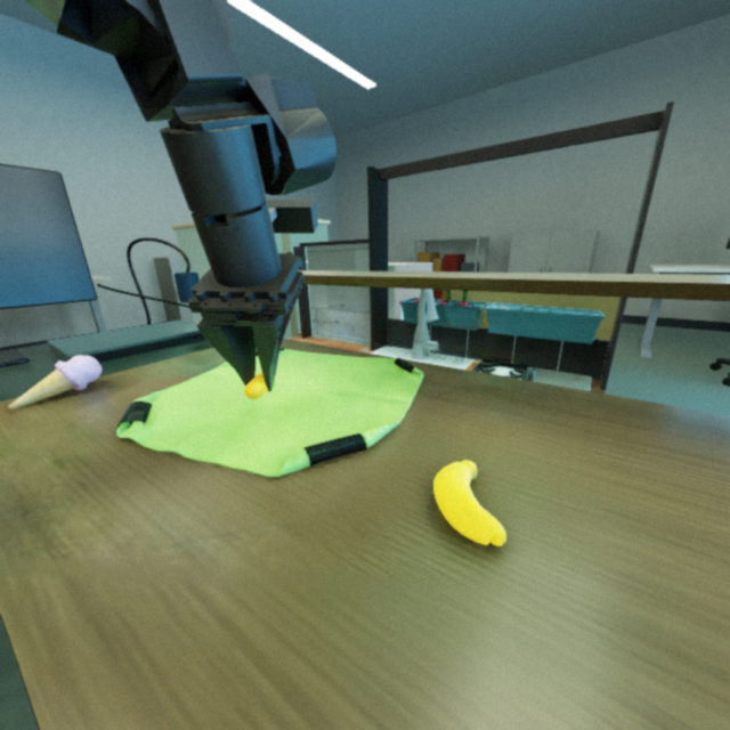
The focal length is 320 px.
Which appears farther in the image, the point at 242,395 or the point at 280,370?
the point at 280,370

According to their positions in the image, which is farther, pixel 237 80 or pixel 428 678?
pixel 237 80

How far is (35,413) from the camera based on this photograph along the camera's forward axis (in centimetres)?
34.0

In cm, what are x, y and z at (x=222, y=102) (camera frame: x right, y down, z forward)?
(-10.2, -18.9, 22.9)

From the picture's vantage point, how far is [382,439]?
278mm

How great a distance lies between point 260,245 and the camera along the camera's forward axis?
248 millimetres

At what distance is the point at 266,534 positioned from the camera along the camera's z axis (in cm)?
18.5

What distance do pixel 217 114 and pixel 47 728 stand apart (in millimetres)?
307

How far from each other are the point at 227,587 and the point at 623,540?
21.2 centimetres

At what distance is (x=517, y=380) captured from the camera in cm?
40.0

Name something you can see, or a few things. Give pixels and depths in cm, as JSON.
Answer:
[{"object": "purple ice cream cone", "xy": [67, 375], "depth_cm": 37.6}, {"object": "yellow banana", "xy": [481, 532], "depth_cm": 16.8}, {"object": "green cloth", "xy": [260, 434], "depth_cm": 28.8}]

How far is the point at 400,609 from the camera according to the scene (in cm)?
14.5

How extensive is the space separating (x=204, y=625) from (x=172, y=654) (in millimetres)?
13

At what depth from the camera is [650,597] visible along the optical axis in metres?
0.15

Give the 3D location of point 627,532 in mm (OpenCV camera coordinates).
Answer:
(150, 95, 182)

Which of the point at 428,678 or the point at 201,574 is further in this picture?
the point at 201,574

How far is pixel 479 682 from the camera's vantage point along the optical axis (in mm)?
119

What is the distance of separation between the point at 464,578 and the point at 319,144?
0.31 metres
